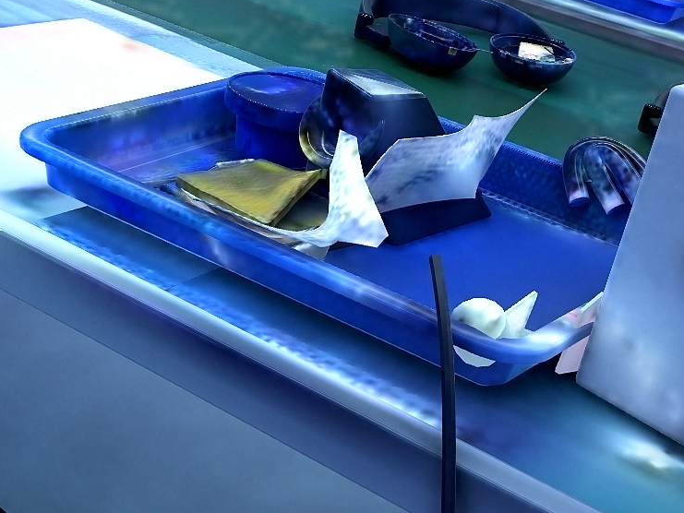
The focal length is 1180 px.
The scene depth at the spot at 642,25 is 1162 millimeters.
Measured from the camera, the dark blue headphones at 533,59 are 888 millimeters away.
Measured point to point, the spot at 672,178 and the crumpled white sheet at 352,216 are 124 millimeters apart.
The range from the camera to the spot at 77,134 is 556 millimeters.
Along the camera's viewing axis, the crumpled white sheet at 352,216 is 473 millimeters out.
From the dark blue headphones at 533,59 to the spot at 77,134 it is 437 millimeters.
Along the depth axis, the spot at 300,157 lies beyond the spot at 671,455 by 178 millimeters.
The distance between the lens and the spot at 526,180 is 642 millimeters.
